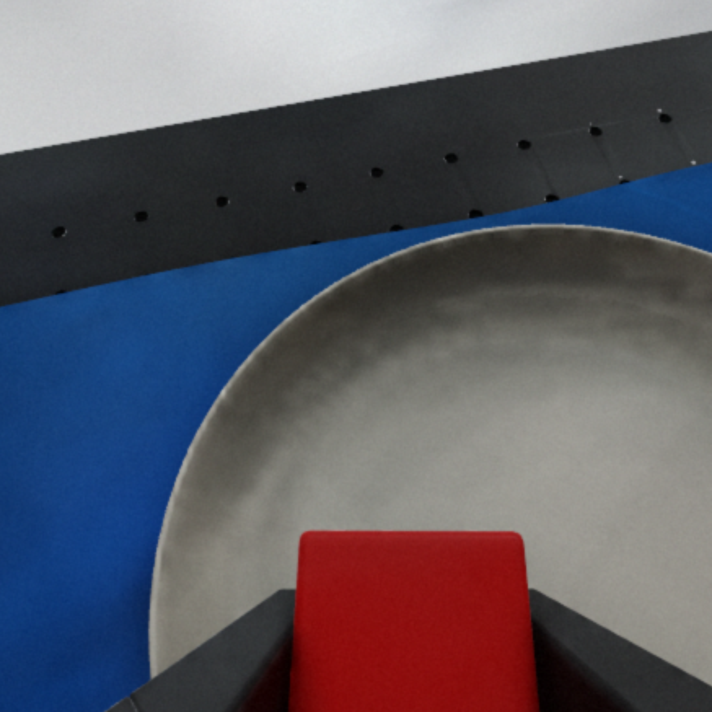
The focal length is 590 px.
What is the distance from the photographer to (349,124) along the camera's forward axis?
24.8 cm

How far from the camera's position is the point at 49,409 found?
0.592 feet

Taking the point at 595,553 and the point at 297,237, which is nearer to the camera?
the point at 595,553

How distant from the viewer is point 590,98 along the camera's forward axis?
0.253 m

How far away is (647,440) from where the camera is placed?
16.5 cm

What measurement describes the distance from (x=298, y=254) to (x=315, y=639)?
0.521 ft

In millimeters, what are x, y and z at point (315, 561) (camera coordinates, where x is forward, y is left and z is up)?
(72, 5, -26)

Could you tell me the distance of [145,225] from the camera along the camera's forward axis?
22.2cm

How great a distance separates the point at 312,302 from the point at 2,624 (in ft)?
0.382

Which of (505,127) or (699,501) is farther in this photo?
(505,127)

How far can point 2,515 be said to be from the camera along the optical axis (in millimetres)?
163

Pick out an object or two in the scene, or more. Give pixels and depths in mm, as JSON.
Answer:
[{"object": "red block", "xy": [383, 636], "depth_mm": 67}]

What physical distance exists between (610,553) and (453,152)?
15.9cm

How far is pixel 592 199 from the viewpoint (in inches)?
8.68

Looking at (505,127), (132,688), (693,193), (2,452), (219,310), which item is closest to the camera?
(132,688)

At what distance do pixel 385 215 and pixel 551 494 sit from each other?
11.7 centimetres

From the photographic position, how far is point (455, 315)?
0.606 ft

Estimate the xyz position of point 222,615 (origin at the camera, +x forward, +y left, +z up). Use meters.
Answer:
(0.138, 0.033, -0.063)
